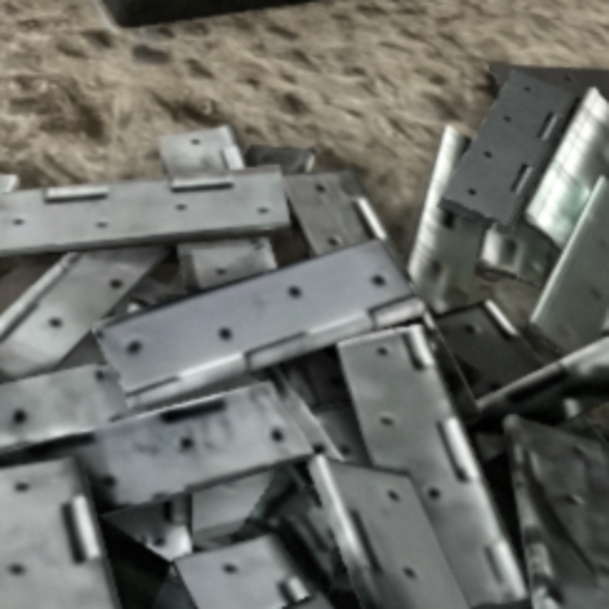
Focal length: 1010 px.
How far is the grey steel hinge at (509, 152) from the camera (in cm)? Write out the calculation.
Real size ≈ 3.7 cm
Edge pixels: (474, 135), (541, 168)
Apparent size = √((541 - 474)² + (168 - 135)²) = 75 px
Distance from the camera = focal length · real size / apparent size = 1010 · 3.7 / 75 = 49.8 cm
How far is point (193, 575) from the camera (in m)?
0.313
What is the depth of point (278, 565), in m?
0.318
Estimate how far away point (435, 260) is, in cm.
47.0
